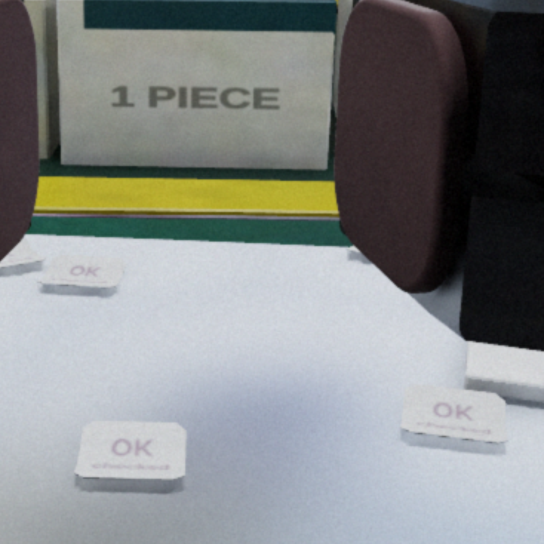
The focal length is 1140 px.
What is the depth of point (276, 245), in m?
0.329
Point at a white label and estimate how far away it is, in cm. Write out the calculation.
Position in the image: (482, 420)
Endpoints: (403, 407), (505, 419)
Size in pixels = sqrt((505 - 403)^2 + (419 - 407)^2) = 103 px
Real size: about 2.0 cm
Depth = focal length * real size / size in pixels = 1140 * 2.0 / 103 = 22.1 cm
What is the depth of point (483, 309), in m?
0.113
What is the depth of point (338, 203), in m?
0.141
